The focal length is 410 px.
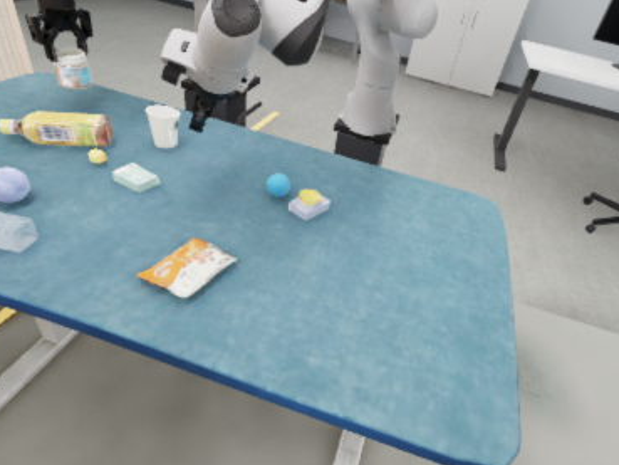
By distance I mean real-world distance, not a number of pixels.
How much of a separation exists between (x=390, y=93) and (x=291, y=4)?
55.0cm

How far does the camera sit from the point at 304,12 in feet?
2.209

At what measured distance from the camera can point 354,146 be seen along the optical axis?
4.042 feet

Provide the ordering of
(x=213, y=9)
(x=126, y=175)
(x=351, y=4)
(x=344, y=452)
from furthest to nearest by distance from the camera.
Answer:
(x=344, y=452) → (x=351, y=4) → (x=126, y=175) → (x=213, y=9)

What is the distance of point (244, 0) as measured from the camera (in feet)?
1.965

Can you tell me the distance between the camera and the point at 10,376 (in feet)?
4.365

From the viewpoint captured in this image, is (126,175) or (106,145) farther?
(106,145)

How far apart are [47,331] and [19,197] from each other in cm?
74.5

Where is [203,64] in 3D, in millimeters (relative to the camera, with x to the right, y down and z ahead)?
(-165, -272, 685)

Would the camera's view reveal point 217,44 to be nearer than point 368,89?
Yes

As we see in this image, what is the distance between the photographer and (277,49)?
694 millimetres

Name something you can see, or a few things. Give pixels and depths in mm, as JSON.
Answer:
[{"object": "yellow drink bottle", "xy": [81, 130], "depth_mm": 971}, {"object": "purple ball", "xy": [5, 178], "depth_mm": 788}]

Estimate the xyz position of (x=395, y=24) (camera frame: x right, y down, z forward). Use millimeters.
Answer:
(219, -524, 1006)

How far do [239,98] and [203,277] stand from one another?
0.845 metres

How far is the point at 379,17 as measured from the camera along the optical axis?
102.4 cm

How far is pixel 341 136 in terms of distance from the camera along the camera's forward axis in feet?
4.030

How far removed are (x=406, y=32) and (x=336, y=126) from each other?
1.084 feet

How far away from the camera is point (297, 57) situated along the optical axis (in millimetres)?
697
